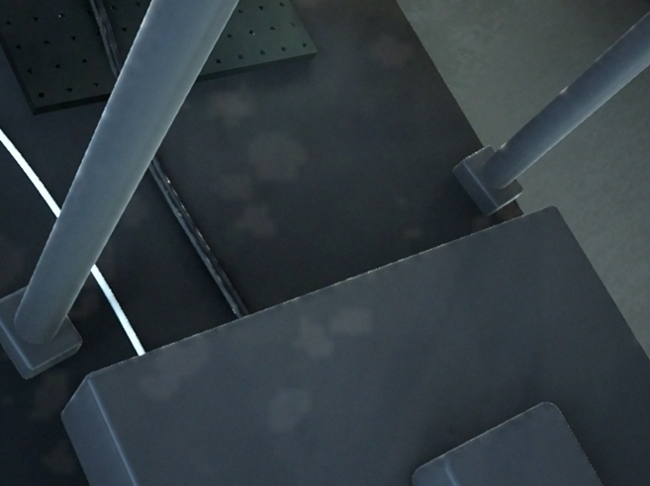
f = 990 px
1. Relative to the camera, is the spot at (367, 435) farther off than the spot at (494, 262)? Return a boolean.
false
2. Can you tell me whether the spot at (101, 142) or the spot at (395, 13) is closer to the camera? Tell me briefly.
The spot at (101, 142) is nearer the lens.
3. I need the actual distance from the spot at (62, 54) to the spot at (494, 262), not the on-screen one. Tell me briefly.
Roughly 41.9 cm in a straight line.
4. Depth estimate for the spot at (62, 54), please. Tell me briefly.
86.6 cm or so.
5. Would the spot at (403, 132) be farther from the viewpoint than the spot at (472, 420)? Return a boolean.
true
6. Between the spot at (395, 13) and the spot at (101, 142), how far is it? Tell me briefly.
~64.7 cm
